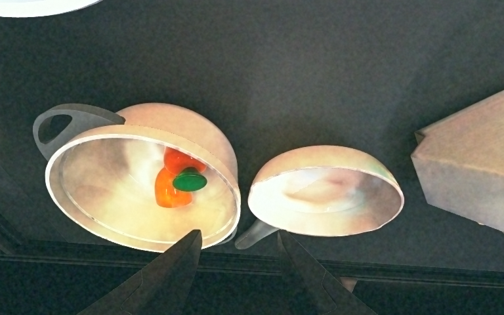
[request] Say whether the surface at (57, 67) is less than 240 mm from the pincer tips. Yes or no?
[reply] yes
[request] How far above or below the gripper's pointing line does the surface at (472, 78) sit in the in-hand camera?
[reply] up: 76 mm
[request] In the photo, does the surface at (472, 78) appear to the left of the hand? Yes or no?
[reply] no
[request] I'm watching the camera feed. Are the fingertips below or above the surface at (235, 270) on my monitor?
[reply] above
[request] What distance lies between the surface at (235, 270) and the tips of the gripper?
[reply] 215 mm
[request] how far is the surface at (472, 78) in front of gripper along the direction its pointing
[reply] 65 mm
